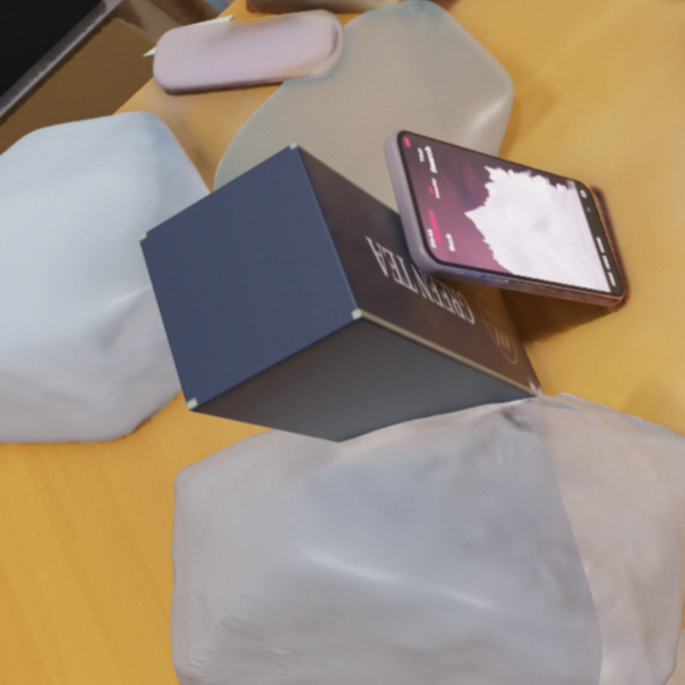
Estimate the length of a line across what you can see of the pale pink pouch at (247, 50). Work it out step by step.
Physical size: about 4.7 cm
Edges: (244, 19), (252, 83)
Size in pixels = sqrt((252 - 244)^2 + (83 - 19)^2) = 64 px
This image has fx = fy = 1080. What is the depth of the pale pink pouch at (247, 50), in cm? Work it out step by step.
Depth = focal length * physical size / size in pixels = 1080 * 4.7 / 64 = 79.3 cm
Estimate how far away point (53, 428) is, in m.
0.719
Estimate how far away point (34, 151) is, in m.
0.779
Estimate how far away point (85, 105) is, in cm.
124.9
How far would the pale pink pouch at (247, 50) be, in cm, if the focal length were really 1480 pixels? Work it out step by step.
Depth = focal length * physical size / size in pixels = 1480 * 4.7 / 64 = 108.7 cm
